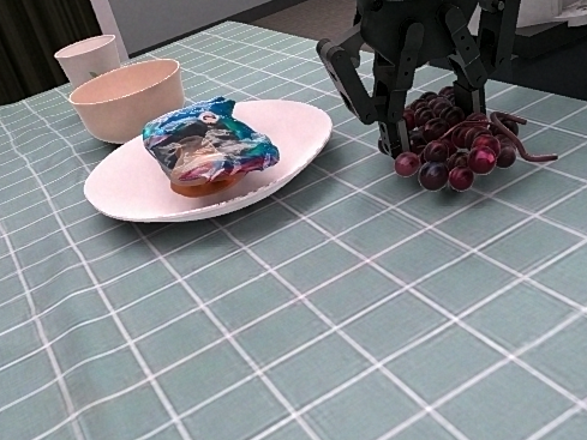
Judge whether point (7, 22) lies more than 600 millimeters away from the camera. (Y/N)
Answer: Y
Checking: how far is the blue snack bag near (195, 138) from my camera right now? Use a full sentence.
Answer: The depth of the blue snack bag near (195, 138) is 505 millimeters.
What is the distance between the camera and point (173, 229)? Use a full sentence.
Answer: From the viewpoint of this photo, point (173, 229) is 510 millimeters away.
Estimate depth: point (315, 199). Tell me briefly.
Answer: The z-distance from the camera to point (315, 199) is 497 millimeters.
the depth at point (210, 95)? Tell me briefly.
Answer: The picture puts point (210, 95) at a depth of 769 millimeters.
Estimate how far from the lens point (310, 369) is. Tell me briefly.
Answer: The picture puts point (310, 369) at a depth of 344 millimeters.
